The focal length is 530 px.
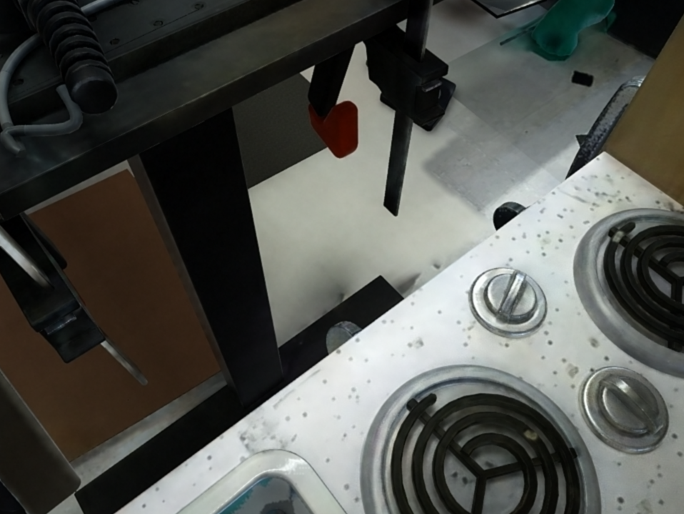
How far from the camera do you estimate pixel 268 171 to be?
3.830 feet

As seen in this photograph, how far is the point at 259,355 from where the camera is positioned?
2.412 ft

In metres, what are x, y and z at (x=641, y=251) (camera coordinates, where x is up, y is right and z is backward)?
(0.004, 0.215, -0.383)

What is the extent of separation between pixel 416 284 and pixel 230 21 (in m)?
0.778

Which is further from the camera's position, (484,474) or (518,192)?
(518,192)

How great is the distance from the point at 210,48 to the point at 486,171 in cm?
98.5

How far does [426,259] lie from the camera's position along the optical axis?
41.71 inches

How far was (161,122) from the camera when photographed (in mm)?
265

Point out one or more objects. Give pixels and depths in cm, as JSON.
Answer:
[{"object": "stove knob", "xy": [510, 304], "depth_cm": 35.1}, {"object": "green bag", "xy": [572, 18], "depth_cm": 136.7}, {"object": "hob knob", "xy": [616, 400], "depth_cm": 32.4}]

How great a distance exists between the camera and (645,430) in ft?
1.036

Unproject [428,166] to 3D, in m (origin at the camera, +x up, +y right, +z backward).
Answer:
(0.201, 0.194, -1.194)

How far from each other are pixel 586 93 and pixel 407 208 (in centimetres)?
61.2

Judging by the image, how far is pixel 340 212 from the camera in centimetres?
111.5

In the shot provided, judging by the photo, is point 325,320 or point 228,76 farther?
point 325,320

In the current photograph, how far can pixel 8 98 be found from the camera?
0.819 feet

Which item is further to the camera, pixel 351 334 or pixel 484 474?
pixel 351 334

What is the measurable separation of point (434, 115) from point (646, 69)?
1.333 metres

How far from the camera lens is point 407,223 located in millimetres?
1106
